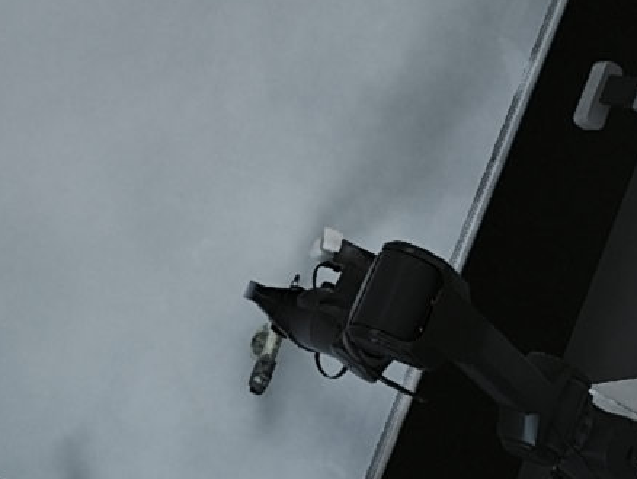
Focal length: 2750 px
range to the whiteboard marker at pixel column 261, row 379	293 centimeters
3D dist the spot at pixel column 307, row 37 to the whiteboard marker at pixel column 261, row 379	39 centimeters
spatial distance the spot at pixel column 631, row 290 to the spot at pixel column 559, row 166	33 centimeters
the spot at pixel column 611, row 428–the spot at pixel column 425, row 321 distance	29 centimeters
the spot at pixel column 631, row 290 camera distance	374 centimeters
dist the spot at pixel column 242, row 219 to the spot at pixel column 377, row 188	17 centimeters
